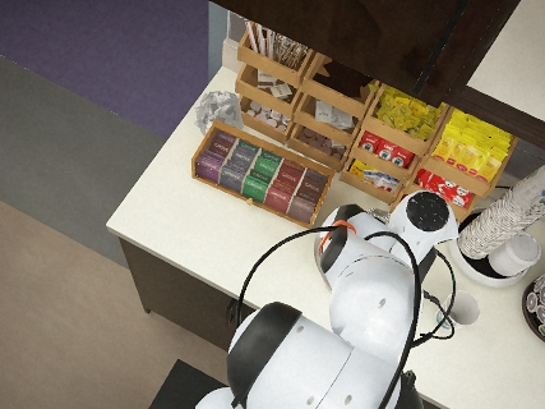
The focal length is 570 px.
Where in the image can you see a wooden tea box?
(275, 191)

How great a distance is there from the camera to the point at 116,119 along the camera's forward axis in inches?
102.87

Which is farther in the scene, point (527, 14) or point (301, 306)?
point (301, 306)

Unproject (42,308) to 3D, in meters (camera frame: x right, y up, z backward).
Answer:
(-0.880, -0.398, -2.206)

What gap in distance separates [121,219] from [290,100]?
0.533m

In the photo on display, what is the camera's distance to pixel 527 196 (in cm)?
120.6

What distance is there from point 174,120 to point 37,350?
1135mm

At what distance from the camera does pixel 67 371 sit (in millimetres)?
2115

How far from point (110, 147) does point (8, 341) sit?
90.2 cm

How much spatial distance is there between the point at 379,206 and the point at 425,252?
0.642 meters

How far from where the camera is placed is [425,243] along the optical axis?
0.899 meters

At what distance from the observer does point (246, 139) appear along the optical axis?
1488mm

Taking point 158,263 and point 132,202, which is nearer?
point 132,202

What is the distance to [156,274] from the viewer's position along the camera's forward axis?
5.522 ft

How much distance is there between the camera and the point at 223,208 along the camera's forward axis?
59.07 inches

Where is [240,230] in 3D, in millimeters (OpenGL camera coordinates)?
(-82, -68, -1478)

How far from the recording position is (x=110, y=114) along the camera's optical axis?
2.621 m

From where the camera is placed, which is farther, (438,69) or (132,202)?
(132,202)
